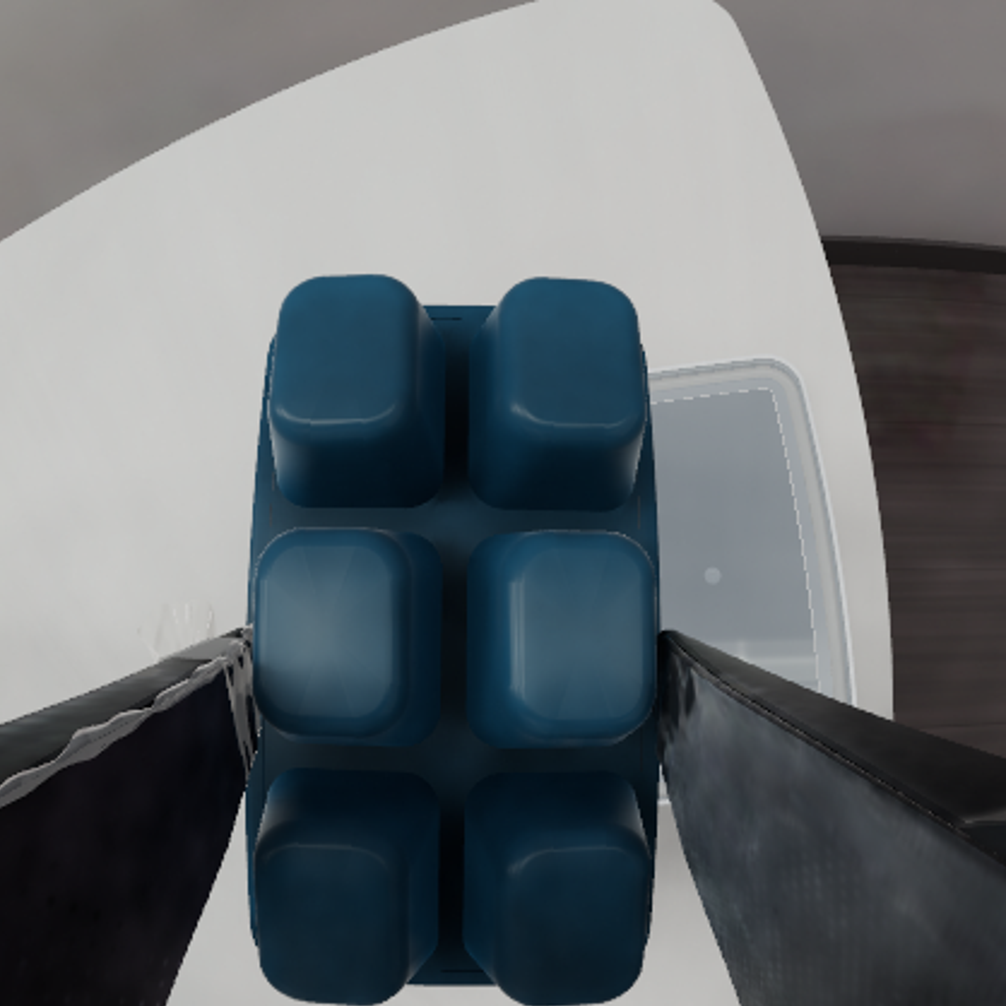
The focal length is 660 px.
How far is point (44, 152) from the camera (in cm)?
58.0
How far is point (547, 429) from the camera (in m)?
0.080
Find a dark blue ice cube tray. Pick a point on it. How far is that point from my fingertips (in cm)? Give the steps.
Where the fingertips would meet: at (455, 670), depth ~ 9.0 cm
Dark blue ice cube tray: at (480, 453), depth ~ 9.4 cm
Forward = object depth - fingertip depth = 9.4 - 9.0 = 0.4 cm
Right of the fingertips ~ 0.4 cm
Down from the fingertips ~ -3.0 cm
Straight-line distance = sqrt(forward**2 + right**2 + down**2) = sqrt(0.4**2 + 0.4**2 + (-3.0)**2) = 3.1 cm
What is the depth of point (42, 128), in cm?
53.9
